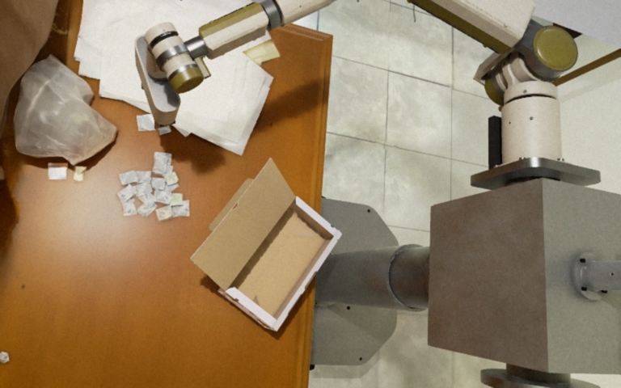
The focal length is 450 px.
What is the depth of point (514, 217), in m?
0.685
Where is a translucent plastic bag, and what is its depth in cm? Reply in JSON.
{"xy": [41, 107], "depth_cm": 89.9}
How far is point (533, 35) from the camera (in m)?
0.742
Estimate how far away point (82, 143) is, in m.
0.952
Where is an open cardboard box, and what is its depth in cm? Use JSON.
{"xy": [277, 235], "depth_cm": 113.7}
